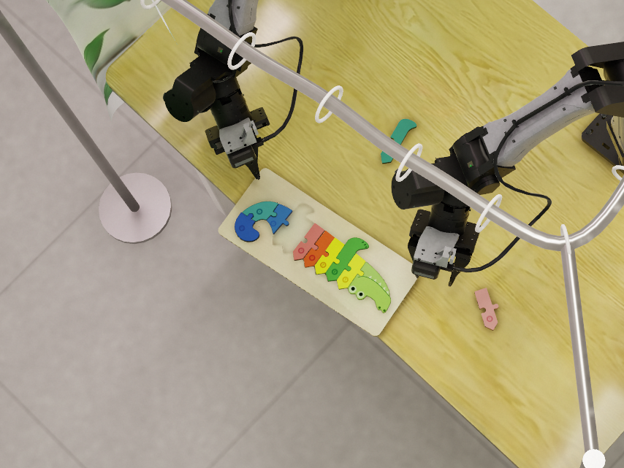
Give an estimate of the overall length of the wooden crocodile puzzle board @ 308,215. [metres] No need to be exact.
Approximately 0.3 meters
is the wooden crocodile puzzle board @ 308,215 thinner than 0.2 meters across
Yes
For this image, determine the depth of the wooden crocodile puzzle board @ 308,215. [metres] No need to be exact.
Approximately 2.6 meters
